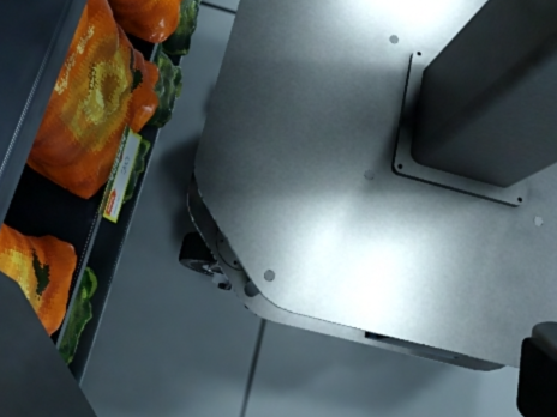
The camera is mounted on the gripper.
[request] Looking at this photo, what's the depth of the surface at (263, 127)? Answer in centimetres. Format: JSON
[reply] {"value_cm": 82.9}
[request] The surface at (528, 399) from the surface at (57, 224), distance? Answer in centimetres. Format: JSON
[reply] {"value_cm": 59.0}
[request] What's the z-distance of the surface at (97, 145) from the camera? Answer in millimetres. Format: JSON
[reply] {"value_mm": 680}
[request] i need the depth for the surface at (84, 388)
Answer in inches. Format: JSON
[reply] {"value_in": 44.1}
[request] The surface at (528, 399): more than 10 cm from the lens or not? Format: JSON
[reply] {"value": true}
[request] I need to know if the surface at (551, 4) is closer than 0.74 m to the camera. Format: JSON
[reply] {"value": true}
